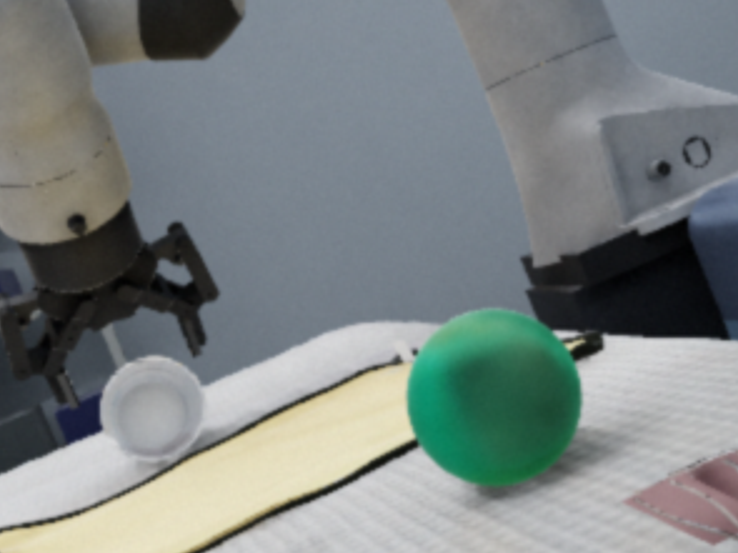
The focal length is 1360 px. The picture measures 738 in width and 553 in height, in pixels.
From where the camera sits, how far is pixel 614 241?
0.955 m

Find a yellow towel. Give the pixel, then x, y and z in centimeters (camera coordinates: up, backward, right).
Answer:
(128, 526), at (-12.8, -71.3, -12.3)

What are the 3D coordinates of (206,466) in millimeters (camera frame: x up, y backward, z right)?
(-111, -812, -95)

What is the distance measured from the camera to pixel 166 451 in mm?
1000

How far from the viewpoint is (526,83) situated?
0.992 m

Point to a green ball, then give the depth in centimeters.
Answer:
(496,376), 45.3 centimeters

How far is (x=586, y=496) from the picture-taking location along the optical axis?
0.424 meters

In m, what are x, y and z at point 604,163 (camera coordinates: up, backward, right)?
(0.081, -0.968, 0.168)

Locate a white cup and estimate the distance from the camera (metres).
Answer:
[158, 414], 1.053 metres

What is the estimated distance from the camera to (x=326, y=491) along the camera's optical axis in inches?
23.73

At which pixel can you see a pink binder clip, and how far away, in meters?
[726,479], 0.303 meters

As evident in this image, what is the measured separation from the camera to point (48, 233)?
84.6 cm

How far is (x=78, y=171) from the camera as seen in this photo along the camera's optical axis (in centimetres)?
82.7

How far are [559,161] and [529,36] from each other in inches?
3.69

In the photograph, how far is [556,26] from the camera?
0.982 m
